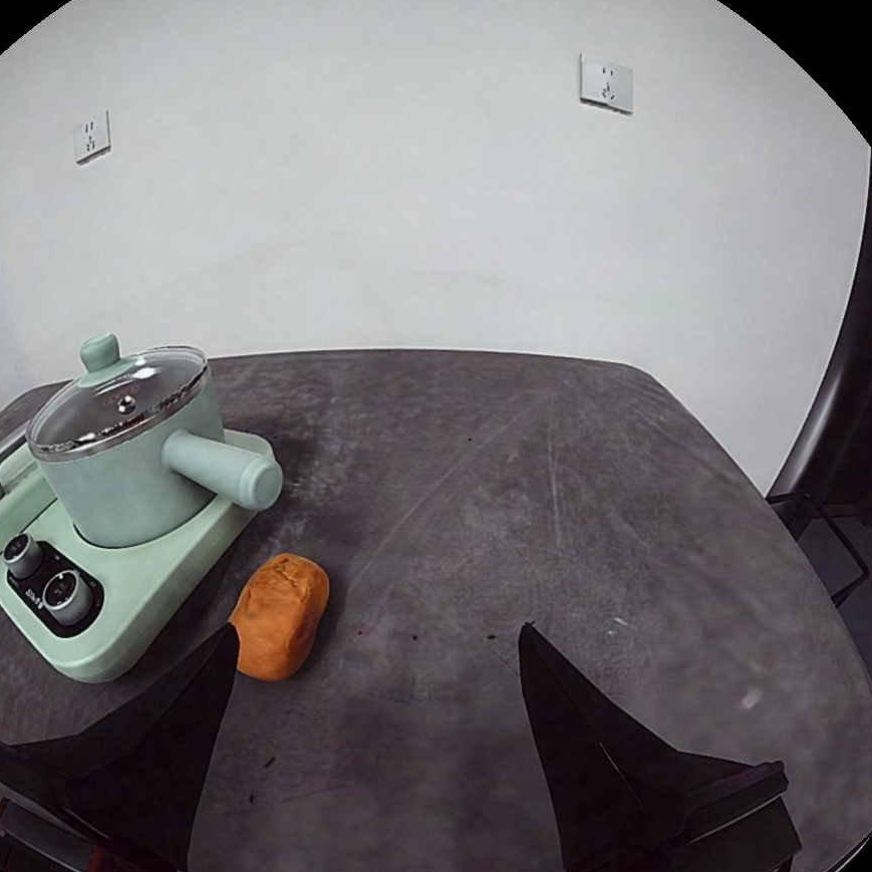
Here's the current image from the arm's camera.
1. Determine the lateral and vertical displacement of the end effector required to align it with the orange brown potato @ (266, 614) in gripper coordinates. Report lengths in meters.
The alignment correction needed for the orange brown potato @ (266, 614) in gripper coordinates is 0.07 m to the left and 0.06 m down.
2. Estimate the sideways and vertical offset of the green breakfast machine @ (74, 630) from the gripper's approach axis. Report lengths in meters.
In the gripper's frame, pointing the fingers straight at the green breakfast machine @ (74, 630) calls for a shift of 0.20 m to the left and 0.07 m down.
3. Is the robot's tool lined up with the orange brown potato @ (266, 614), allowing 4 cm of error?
Nope.
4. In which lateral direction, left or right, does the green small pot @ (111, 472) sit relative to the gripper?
In this image, the green small pot @ (111, 472) sits on the gripper's left.
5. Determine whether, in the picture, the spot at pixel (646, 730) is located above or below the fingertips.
In the picture, the spot at pixel (646, 730) is below the fingertips.
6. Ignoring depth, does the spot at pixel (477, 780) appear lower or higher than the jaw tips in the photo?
In the photo, the spot at pixel (477, 780) appears lower than the jaw tips.
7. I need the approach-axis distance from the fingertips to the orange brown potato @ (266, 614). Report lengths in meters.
In the gripper's forward direction, the gap from the tips to the orange brown potato @ (266, 614) measures 0.08 m.
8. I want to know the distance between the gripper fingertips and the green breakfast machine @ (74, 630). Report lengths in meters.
Right now, the green breakfast machine @ (74, 630) is 0.21 m from the gripper tips.
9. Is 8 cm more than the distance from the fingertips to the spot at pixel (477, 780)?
Nope.
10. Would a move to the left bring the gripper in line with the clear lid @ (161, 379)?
Yep.
